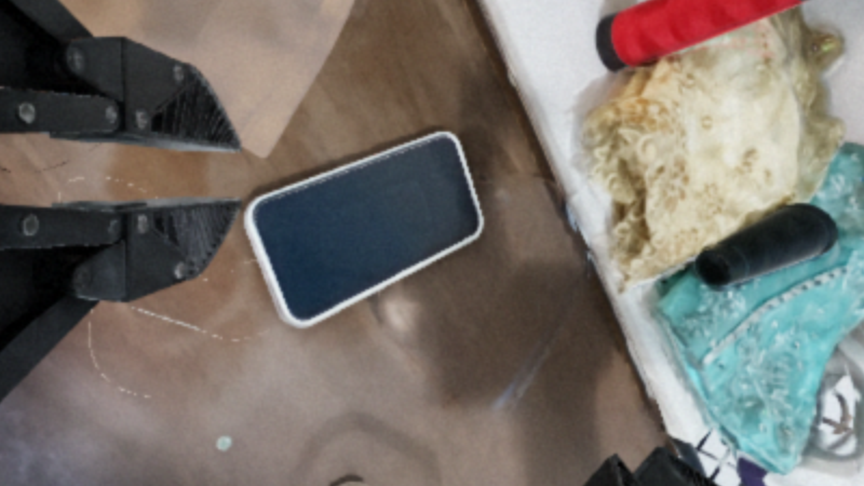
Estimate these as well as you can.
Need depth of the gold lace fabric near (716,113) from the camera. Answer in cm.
Roughly 36.7 cm
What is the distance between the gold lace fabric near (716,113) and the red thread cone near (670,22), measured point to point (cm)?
Roughly 9.0 cm
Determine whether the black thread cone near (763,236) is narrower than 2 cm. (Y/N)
N
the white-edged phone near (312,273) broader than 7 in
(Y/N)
N
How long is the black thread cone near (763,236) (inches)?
Roughly 4.6 in
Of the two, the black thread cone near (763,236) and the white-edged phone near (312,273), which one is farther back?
The black thread cone
